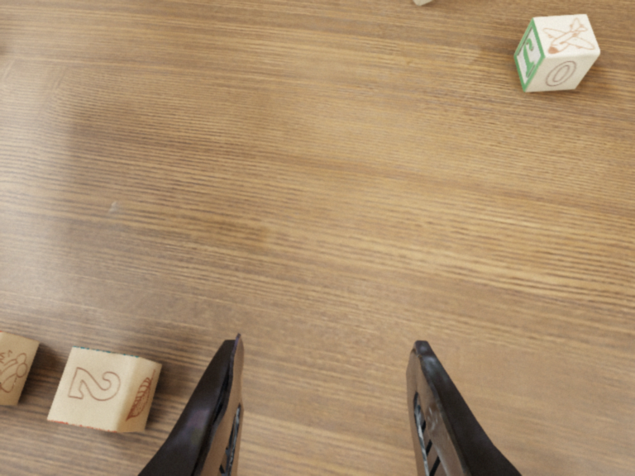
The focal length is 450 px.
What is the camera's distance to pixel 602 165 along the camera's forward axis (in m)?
0.249

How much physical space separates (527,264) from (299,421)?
0.449 ft

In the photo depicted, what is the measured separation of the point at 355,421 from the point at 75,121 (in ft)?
0.771

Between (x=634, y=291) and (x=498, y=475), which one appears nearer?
(x=498, y=475)

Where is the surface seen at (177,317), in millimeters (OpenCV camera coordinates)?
(-70, 40, 225)

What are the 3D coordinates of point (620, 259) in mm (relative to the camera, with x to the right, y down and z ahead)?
(154, 11, 228)

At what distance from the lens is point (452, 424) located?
0.289 ft

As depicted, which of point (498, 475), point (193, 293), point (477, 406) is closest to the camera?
point (498, 475)

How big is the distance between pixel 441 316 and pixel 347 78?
0.155 meters

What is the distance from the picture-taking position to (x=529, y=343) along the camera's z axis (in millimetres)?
214

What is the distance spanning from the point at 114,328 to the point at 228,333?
0.188 feet

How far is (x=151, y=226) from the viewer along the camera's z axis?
244 mm

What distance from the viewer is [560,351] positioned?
212mm

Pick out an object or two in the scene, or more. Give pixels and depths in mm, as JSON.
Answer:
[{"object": "white block", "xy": [553, 55], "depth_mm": 242}]

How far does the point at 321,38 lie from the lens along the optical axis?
29.1cm

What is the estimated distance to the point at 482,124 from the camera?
0.262 metres

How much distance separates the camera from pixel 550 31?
0.248 meters

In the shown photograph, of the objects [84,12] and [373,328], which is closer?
[373,328]
